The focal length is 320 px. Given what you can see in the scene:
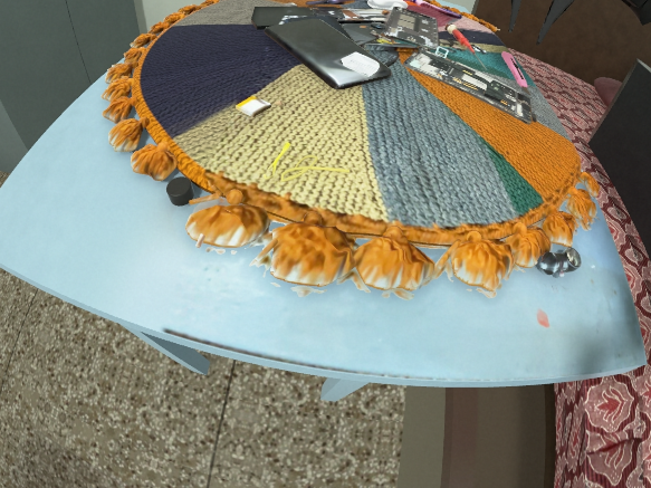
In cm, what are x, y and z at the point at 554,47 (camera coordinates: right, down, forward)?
(83.3, -69.1, 77.0)

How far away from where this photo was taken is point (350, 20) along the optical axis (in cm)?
34.3

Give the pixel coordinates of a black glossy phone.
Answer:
(321,48)

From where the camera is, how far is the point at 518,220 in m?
0.185

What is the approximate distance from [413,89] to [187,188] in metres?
0.216

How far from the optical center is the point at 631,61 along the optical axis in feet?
2.208

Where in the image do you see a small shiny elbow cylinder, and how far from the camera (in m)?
(555, 259), 0.159 m

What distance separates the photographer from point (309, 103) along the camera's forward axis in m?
0.231

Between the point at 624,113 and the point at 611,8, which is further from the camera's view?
the point at 611,8

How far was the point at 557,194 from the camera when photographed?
204mm

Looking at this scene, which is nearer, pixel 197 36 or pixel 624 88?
pixel 197 36

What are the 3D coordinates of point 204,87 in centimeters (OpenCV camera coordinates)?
(-10.5, -13.3, 23.6)

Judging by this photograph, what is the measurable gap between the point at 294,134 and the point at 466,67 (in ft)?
0.812

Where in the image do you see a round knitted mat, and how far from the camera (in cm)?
[476, 159], 21.4 cm

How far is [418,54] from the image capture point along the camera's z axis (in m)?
0.303

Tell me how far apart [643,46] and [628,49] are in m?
0.091

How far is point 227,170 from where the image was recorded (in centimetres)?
18.5

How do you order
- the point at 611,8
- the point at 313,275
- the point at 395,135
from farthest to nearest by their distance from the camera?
the point at 611,8
the point at 395,135
the point at 313,275

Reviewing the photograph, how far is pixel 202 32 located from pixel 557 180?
0.419m

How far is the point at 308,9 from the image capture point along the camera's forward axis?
363 mm
